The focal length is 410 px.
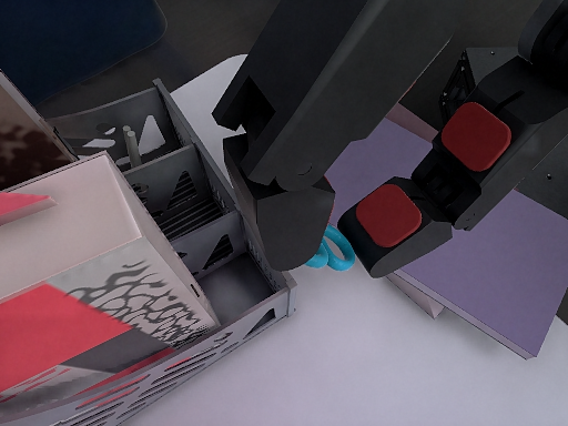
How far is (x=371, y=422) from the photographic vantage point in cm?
36.0

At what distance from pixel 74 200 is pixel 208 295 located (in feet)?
0.877

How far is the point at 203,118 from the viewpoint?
49.5 centimetres

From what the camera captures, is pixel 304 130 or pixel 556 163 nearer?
pixel 304 130

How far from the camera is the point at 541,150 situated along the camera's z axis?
0.212 metres

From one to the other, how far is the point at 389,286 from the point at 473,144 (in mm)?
225

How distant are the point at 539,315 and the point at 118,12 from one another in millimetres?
1366

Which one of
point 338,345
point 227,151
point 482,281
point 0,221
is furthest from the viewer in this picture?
point 338,345

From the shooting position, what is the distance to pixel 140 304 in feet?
0.610

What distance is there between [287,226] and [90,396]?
0.161 m

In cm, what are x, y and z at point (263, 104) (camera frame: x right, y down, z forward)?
(-0.8, -4.0, 15.2)

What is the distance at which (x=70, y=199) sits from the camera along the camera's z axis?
145 millimetres

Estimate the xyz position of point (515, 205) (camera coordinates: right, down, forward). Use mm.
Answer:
(213, -7, 382)

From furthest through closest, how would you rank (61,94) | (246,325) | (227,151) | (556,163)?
(61,94)
(556,163)
(246,325)
(227,151)

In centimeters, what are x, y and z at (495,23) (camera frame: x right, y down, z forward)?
(80.2, -71.7, 157.2)

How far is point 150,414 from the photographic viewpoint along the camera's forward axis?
0.361 m

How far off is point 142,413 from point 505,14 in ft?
5.995

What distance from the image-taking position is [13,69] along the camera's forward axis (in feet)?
3.947

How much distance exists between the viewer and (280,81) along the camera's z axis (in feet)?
0.437

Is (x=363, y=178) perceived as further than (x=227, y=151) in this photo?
Yes

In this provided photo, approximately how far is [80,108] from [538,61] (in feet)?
4.802

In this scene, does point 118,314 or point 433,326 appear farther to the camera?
point 433,326

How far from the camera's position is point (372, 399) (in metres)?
0.367
